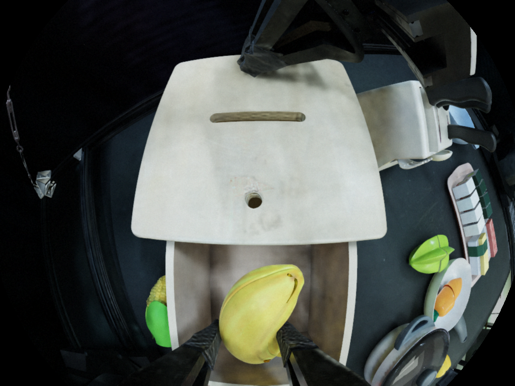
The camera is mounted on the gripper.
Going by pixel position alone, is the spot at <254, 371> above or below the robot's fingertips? below
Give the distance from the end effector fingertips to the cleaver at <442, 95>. approximately 19.7 centimeters
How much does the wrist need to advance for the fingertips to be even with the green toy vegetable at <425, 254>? approximately 6.1 centimeters
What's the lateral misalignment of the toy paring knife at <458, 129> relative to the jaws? 18.8 centimeters right
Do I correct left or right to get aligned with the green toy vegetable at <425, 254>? right
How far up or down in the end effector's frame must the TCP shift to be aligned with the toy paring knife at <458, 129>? 13.1 centimeters up
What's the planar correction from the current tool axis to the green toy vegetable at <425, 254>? 21.0 centimeters right, 1.2 centimeters down
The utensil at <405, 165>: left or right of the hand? right
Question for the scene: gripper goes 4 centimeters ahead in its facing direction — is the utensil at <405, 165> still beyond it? yes
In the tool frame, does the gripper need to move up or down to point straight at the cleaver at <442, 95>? up
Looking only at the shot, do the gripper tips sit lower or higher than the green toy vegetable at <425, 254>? lower
